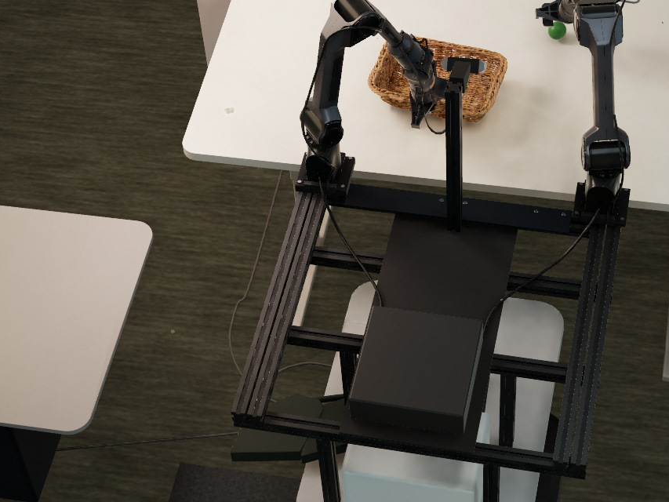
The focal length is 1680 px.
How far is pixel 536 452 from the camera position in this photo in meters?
3.29

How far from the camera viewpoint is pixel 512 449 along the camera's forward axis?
329.5 cm

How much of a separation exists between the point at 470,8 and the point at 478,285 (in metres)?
0.90

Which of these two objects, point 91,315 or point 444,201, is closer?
point 444,201

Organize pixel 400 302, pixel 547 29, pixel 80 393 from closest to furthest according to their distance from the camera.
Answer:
pixel 400 302 < pixel 80 393 < pixel 547 29

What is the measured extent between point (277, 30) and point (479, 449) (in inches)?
52.13

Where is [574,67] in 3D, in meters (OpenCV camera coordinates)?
(0.572, -0.436, 3.997)

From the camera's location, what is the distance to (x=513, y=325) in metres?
3.87

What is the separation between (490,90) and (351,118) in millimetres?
330

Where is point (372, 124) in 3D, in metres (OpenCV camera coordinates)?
(0.090, -0.296, 3.918)

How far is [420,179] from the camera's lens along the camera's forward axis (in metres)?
3.81

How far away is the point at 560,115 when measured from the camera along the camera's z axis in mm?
3900

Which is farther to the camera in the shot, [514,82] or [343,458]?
[514,82]

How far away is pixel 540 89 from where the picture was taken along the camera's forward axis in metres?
3.96

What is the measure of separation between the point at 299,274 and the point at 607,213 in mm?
670

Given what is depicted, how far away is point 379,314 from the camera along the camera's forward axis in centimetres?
343.5

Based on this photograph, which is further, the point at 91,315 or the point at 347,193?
the point at 91,315

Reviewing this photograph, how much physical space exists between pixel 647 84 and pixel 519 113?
1.034 feet

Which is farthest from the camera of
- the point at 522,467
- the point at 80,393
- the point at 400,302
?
the point at 80,393

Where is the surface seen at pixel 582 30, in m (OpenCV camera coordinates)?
(0.516, -0.460, 3.495)

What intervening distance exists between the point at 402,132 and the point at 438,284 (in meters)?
0.48

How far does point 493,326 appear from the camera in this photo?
3483 millimetres

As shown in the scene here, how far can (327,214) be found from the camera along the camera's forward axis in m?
4.70
